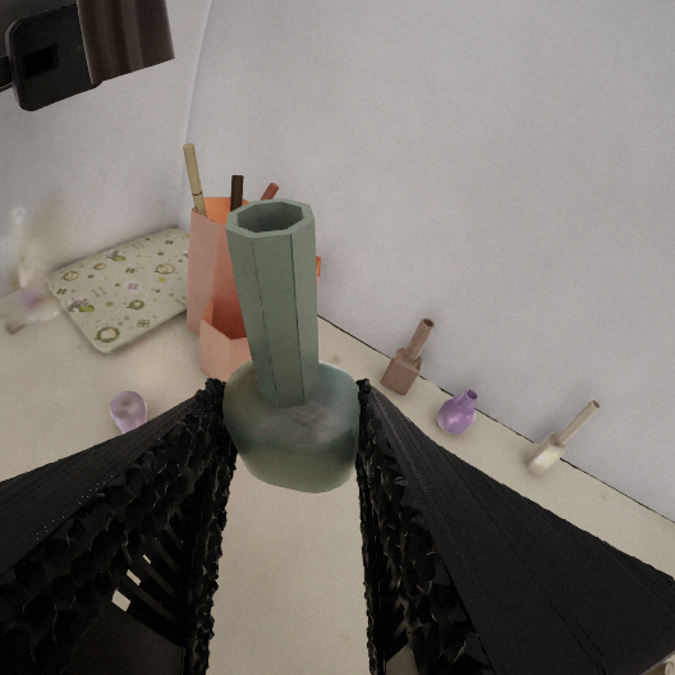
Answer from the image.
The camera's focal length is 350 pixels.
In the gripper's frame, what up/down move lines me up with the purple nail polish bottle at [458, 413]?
Down: 5.5 inches.
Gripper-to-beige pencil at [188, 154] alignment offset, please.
Left: 3.3 inches / up: 2.5 inches.
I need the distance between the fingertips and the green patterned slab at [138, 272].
13.2 inches.
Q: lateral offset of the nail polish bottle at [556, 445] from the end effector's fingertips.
Right: 8.1 inches.
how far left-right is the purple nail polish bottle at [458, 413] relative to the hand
Right: 4.6 inches.
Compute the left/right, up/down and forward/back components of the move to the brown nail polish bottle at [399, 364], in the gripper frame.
Right: 2.7 inches / down: 4.5 inches / forward: 7.1 inches.
